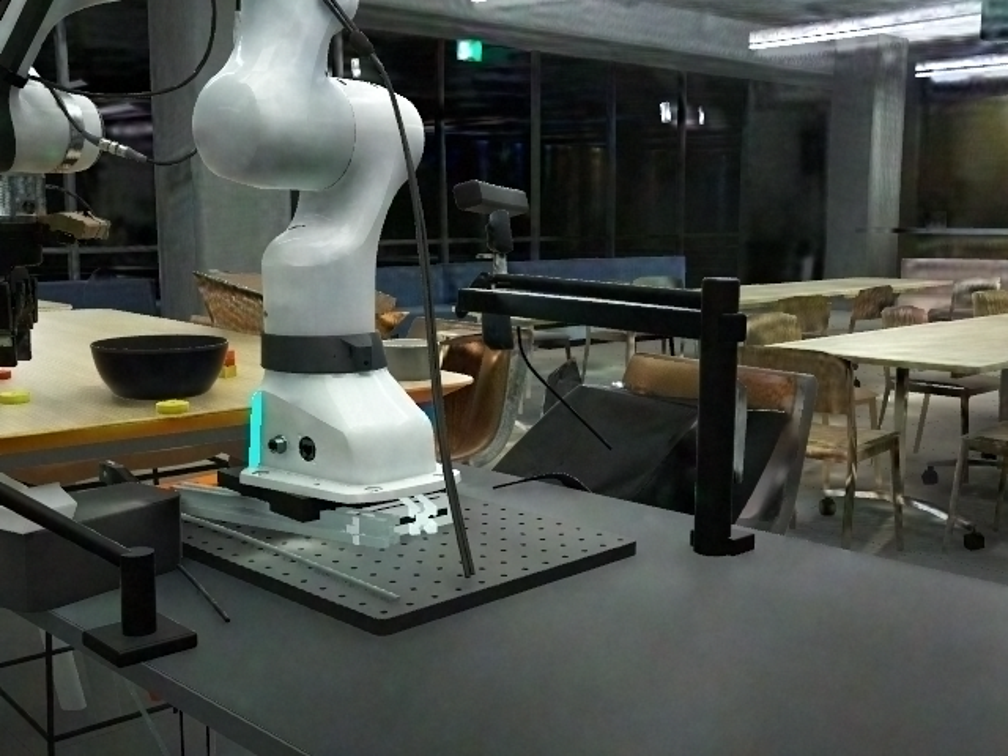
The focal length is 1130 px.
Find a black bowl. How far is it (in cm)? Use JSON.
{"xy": [172, 377], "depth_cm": 137.8}
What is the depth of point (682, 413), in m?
1.636
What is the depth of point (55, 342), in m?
2.003
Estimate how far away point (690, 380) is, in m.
1.888
